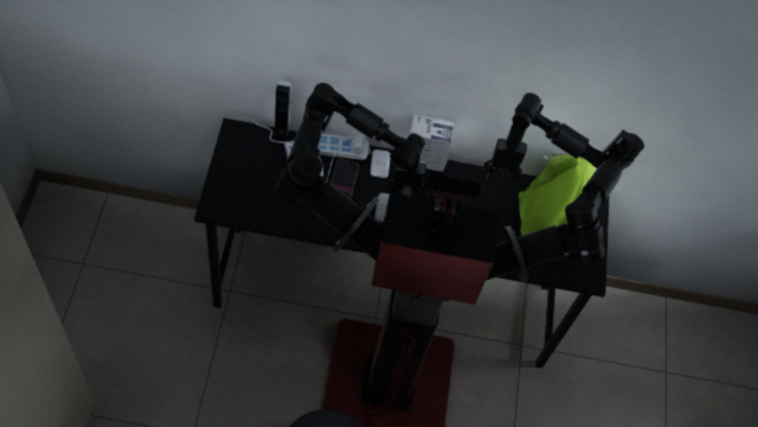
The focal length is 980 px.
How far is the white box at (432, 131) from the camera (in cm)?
331.3
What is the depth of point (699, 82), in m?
2.980
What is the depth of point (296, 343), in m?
3.861
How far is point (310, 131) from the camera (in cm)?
293.2
